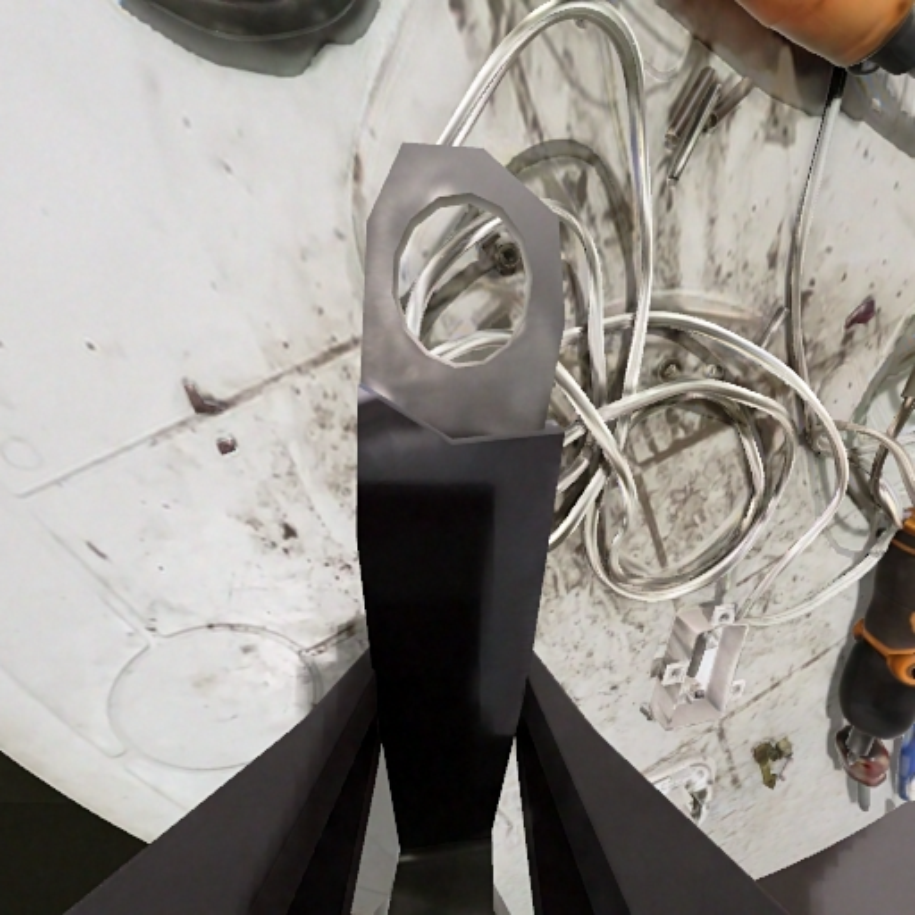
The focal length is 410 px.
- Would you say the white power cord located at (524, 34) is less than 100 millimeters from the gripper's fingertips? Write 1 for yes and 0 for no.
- 0
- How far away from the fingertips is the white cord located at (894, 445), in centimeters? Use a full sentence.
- Distance from the claw tips to the white cord located at (894, 445) is estimated at 23.1 centimeters.
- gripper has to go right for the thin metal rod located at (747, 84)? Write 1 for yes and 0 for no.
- 1
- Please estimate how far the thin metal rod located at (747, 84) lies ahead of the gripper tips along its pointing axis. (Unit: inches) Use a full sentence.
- Along where the gripper points, the separation between its tips and the thin metal rod located at (747, 84) is 4.9 inches.
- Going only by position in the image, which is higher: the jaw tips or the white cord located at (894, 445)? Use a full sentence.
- In the image, the white cord located at (894, 445) appears higher than the jaw tips.
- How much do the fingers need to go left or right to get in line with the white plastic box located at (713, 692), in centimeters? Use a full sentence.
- Relative to the jaws, the side-to-side position of the white plastic box located at (713, 692) is 16.7 centimeters to the right.
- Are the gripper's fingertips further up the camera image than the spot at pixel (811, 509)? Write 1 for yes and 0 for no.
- 0.
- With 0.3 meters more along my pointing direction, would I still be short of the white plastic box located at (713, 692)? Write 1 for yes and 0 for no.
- 0
